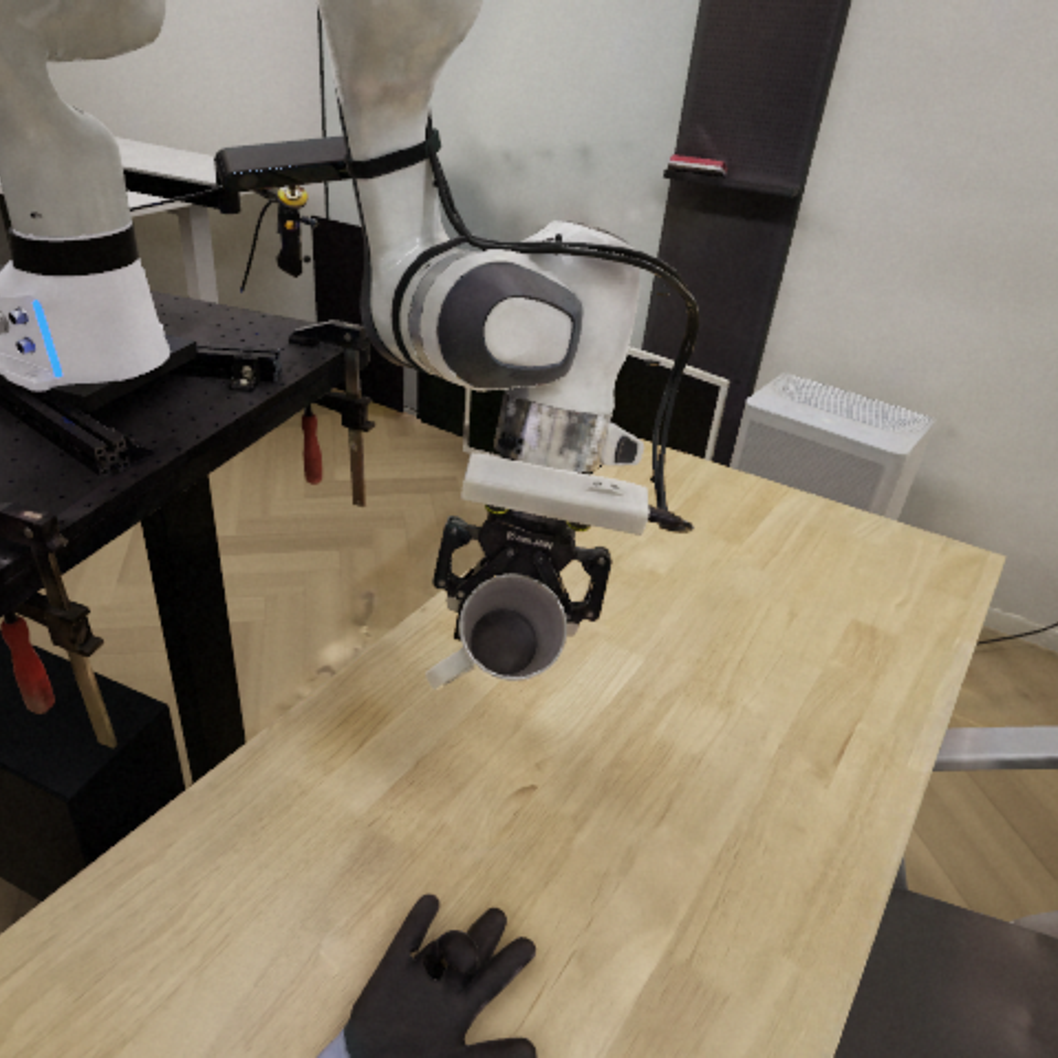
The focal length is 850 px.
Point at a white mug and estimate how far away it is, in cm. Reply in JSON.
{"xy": [492, 638], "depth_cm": 78.3}
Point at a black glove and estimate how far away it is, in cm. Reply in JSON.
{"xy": [415, 1021], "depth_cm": 56.7}
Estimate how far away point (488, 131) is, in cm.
231.0
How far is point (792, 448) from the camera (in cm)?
184.2
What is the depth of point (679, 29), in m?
1.91
